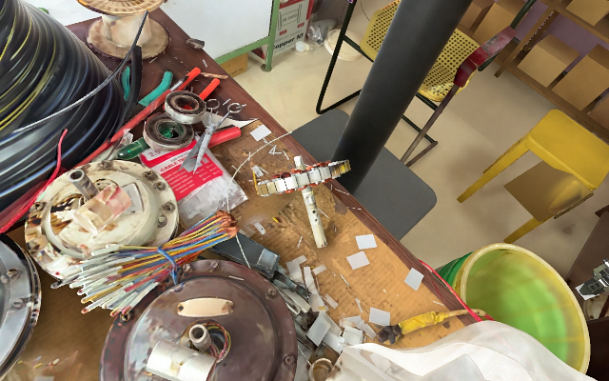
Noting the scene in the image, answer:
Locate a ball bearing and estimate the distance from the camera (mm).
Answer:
(170, 100), 554 mm

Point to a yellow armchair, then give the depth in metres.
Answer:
[451,58], 1.345 metres

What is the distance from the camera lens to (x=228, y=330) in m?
0.365

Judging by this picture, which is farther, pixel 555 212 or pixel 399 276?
pixel 555 212

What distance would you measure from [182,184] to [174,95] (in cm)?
16.0

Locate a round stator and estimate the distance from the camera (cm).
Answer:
[302,178], 42.9 cm

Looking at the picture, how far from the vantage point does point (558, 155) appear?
1277 millimetres

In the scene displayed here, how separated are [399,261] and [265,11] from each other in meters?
1.432

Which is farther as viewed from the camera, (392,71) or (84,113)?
(392,71)

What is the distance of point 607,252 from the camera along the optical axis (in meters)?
1.619

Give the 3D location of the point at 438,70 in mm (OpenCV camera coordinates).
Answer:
(497, -444, 1316)

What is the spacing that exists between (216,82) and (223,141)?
131 millimetres

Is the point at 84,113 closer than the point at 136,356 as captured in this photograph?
No

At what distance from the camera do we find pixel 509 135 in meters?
2.026

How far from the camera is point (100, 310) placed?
407 mm

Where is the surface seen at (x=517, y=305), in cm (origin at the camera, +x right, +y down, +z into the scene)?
(49.7, 26.8, 82.8)

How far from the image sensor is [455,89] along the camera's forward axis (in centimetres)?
117.2

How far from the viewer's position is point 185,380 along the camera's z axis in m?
0.298

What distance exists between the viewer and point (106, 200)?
0.359 metres

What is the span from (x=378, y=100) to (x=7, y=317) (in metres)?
0.789
